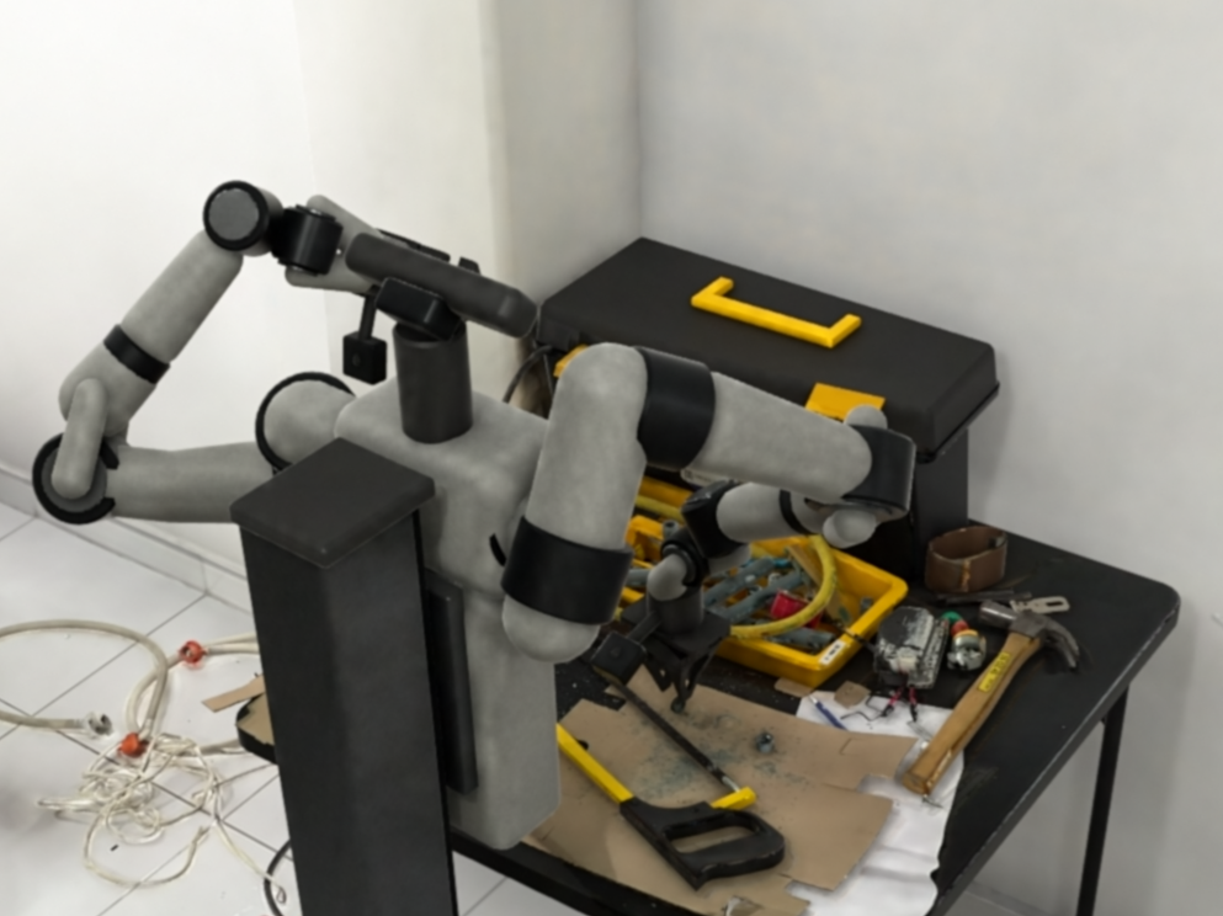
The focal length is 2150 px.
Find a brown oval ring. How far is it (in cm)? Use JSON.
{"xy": [966, 563], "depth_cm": 239.9}
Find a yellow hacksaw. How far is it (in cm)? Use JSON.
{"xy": [733, 858], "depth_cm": 207.1}
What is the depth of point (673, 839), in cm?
212.3
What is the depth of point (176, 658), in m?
3.524
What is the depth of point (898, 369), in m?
2.354
